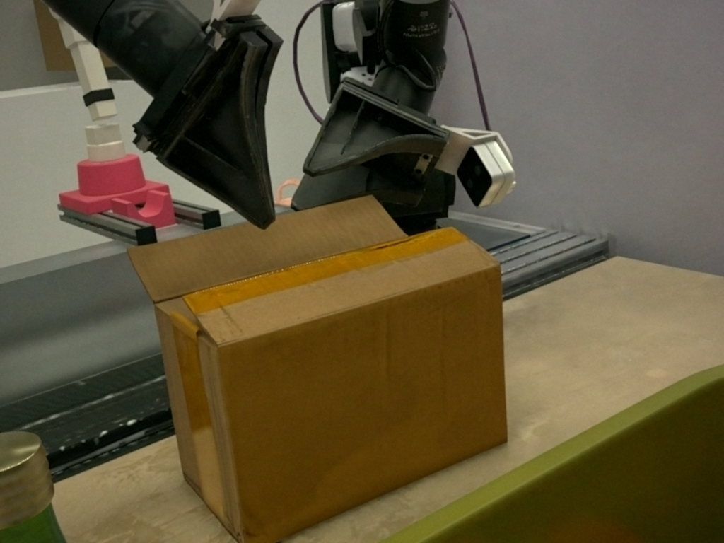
The nearer to the camera, of the brown cardboard box at column 373, row 380 and the spot at pixel column 590, row 398, is the brown cardboard box at column 373, row 380.
The distance between the lens and the spot at pixel column 515, row 289 is 98 centimeters.
The Euclidean distance from the brown cardboard box at column 373, row 380 to the spot at pixel column 302, row 462 measures 7 centimeters.
The depth of the spot at pixel column 302, row 462 is 52 centimeters.
The spot at pixel column 394, row 505 has a depth from the camera of 55 centimeters.
The 3D distance between the spot at pixel column 458, row 216 and the spot at pixel column 546, row 139 comes to 19 centimeters.
The range from the camera to the spot at pixel column 546, row 139 is 110 centimeters.
The estimated depth of the spot at pixel column 652, row 300 from the camera is 86 centimeters.
